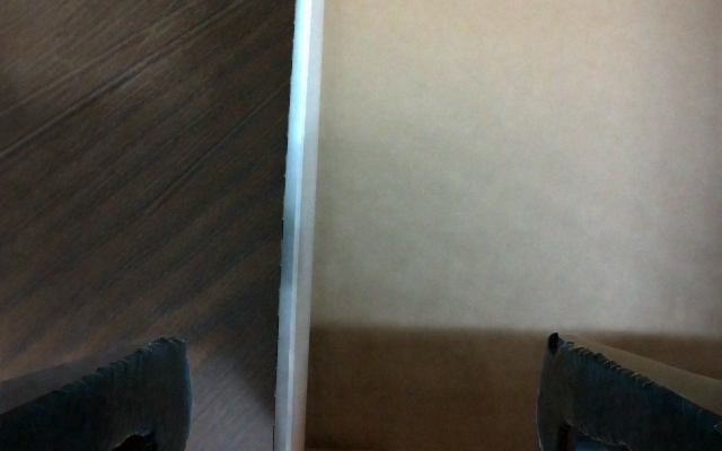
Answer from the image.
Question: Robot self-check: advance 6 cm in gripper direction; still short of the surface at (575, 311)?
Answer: Yes.

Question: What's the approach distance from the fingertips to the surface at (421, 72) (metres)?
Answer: About 0.149 m.

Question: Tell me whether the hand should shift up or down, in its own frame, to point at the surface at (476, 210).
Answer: The gripper should go down.

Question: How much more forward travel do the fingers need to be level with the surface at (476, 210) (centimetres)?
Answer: Around 12.7 cm forward.

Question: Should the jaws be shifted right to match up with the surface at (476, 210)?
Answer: Yes.

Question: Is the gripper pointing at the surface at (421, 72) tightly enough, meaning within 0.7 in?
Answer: No.

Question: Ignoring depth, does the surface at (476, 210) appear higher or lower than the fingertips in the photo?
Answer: In the photo, the surface at (476, 210) appears higher than the fingertips.

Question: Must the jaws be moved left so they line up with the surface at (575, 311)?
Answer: No.

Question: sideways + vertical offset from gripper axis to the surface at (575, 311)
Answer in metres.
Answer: Move 0.070 m right and 0.049 m down.

